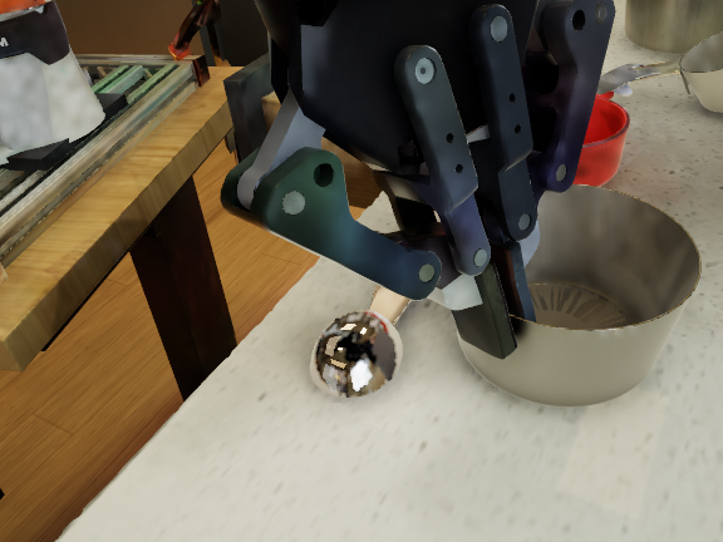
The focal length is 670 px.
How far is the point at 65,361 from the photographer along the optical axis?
5.384 ft

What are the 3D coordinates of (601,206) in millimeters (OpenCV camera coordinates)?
(97, -26, 271)

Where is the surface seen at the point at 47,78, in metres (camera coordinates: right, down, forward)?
(-0.341, -0.209, 0.720)

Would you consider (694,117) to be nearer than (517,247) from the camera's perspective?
No

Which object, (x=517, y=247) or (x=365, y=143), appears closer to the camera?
(x=365, y=143)

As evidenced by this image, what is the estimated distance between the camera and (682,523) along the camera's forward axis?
20.3cm

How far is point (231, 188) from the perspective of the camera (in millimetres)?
164

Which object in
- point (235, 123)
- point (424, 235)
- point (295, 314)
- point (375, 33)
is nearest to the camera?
point (375, 33)

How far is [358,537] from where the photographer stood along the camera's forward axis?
21.0cm

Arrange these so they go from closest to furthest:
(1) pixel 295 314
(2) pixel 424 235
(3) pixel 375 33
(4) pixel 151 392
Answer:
(3) pixel 375 33 → (2) pixel 424 235 → (1) pixel 295 314 → (4) pixel 151 392

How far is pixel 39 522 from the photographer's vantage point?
1293mm

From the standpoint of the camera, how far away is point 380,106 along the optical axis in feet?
0.531

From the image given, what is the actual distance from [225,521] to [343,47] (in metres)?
0.154

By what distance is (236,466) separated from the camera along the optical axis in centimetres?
23.5

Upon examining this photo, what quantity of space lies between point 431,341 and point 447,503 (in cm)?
7.3

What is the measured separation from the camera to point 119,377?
1.581m

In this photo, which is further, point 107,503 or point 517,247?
point 107,503

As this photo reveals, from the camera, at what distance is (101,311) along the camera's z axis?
1781mm

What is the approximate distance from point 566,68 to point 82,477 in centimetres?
140.9

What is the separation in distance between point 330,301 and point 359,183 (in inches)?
14.58

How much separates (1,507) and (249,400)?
4.354 feet

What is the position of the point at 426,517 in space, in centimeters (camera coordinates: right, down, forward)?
(2.0, 7.7, 21.3)

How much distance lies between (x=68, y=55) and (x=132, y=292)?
1.168 meters
